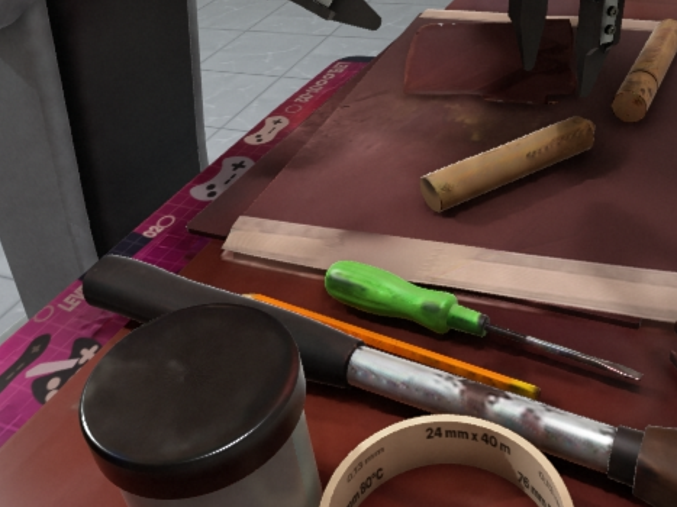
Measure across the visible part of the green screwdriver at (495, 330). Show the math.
Real span ≈ 15.6 cm
Endpoints: (326, 274), (640, 379)
Span in the image = √((640 - 326)² + (379 - 274)²) = 331 px
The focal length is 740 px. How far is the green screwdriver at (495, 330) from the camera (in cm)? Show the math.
Depth = focal length × real span / span in the image = 740 × 15.6 / 331 = 34.9 cm
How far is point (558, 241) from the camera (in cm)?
40.3
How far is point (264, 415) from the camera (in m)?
0.225
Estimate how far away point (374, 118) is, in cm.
54.9
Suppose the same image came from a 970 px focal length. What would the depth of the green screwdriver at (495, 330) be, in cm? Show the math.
Depth = focal length × real span / span in the image = 970 × 15.6 / 331 = 45.7 cm
